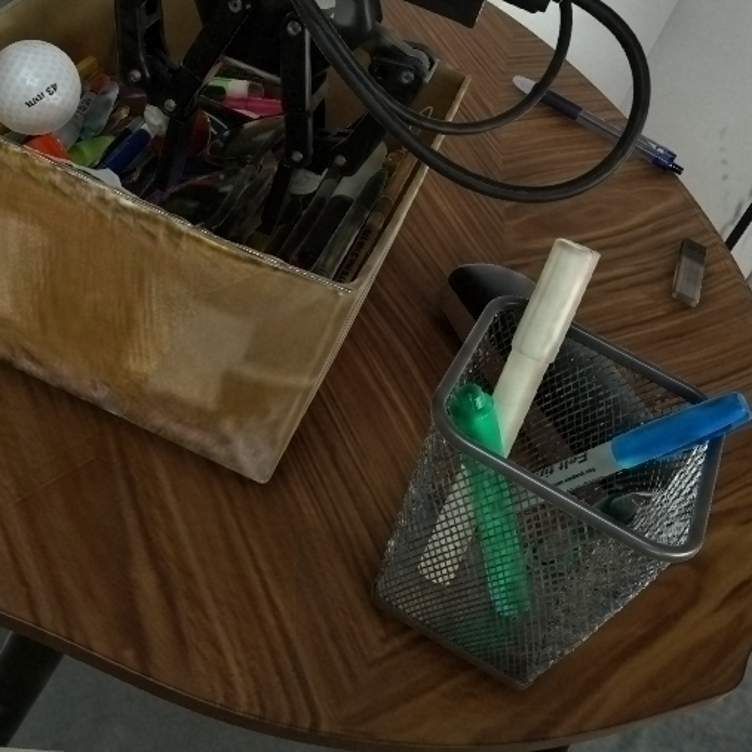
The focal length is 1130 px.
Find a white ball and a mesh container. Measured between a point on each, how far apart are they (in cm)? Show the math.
White ball: pixel (17, 86), depth ≈ 49.1 cm
Mesh container: pixel (408, 604), depth ≈ 43.5 cm
Difference in the image plane ≈ 26.6 cm
Depth difference = 49.1 - 43.5 = 5.6 cm
Straight-line distance = √(difference in the image plane² + depth difference²) = √(26.6² + 5.6²) = 27.2 cm
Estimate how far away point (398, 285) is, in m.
0.619
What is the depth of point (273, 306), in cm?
42.6
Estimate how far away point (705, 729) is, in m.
1.077
